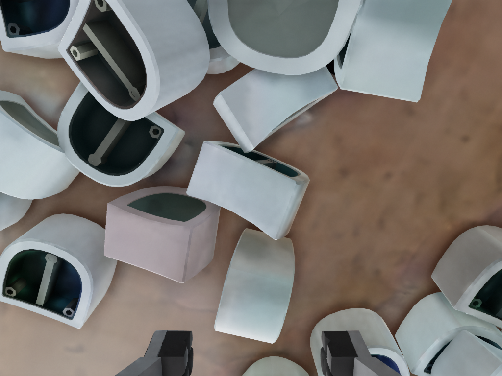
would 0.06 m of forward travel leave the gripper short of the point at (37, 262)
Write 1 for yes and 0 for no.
0
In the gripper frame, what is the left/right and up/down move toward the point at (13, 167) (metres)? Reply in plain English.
Move 0.100 m to the left and 0.071 m up to align with the point at (13, 167).
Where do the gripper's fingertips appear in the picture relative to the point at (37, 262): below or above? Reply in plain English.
In the picture, the gripper's fingertips are below the point at (37, 262).
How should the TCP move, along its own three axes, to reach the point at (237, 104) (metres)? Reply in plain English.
0.008 m to the left, 0.097 m up and 0.012 m forward to reach the point at (237, 104).
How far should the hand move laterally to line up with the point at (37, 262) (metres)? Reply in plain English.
I'd say 0.111 m to the left.
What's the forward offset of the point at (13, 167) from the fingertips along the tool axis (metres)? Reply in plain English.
Around 0.016 m to go.
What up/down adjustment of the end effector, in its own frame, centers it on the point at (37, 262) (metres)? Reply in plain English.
It's 0.019 m up.
